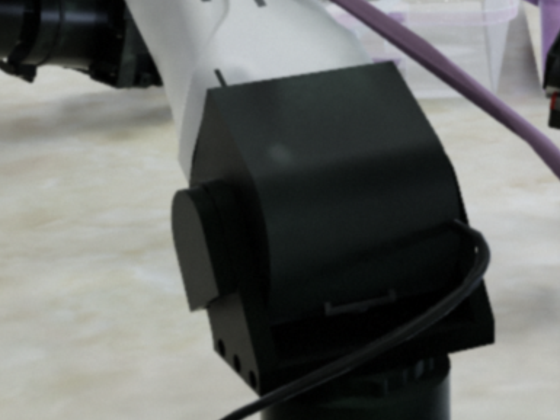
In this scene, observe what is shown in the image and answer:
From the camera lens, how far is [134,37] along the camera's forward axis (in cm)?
101.7

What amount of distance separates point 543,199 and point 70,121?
32.2 centimetres

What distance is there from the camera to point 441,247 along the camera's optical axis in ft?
1.775

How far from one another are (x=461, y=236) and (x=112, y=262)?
1.141 feet

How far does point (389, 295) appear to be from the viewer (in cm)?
54.5

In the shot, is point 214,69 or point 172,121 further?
point 172,121

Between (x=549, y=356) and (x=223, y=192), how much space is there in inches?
9.82

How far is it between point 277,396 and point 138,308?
29.5 centimetres

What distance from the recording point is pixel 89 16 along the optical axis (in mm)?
1022

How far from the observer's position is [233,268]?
1.717ft

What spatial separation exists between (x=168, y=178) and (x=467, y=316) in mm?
440

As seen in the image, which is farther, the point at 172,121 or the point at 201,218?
the point at 172,121

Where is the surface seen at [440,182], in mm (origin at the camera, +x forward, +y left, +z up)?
(537, -50, 9)

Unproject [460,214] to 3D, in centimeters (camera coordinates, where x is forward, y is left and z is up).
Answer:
(55.2, -5.8, -0.1)

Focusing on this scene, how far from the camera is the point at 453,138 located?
1.012m

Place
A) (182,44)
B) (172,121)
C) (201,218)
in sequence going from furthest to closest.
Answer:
(172,121), (182,44), (201,218)

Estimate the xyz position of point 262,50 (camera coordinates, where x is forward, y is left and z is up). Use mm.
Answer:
(563, 6, 52)

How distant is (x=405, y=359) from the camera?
538 millimetres

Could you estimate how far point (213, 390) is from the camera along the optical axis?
71.5 cm

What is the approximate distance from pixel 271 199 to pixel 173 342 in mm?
255

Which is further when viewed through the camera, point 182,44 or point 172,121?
point 172,121

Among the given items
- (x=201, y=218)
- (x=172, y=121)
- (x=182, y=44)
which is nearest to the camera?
(x=201, y=218)

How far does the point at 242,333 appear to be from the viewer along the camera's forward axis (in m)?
0.526
